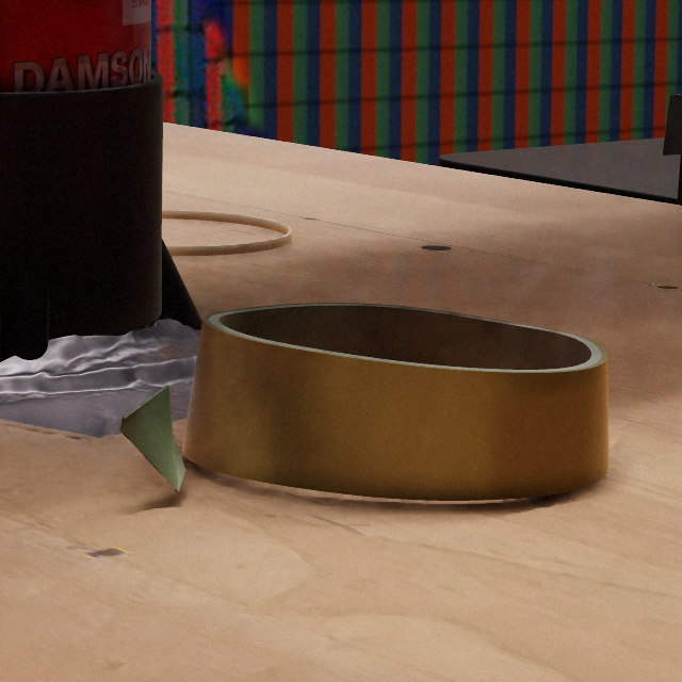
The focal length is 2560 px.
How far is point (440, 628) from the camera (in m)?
0.413
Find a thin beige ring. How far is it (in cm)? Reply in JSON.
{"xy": [206, 250], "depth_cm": 77.8}
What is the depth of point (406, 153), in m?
1.858
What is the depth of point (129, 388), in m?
0.583
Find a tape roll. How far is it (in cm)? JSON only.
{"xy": [417, 387], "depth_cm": 48.2}
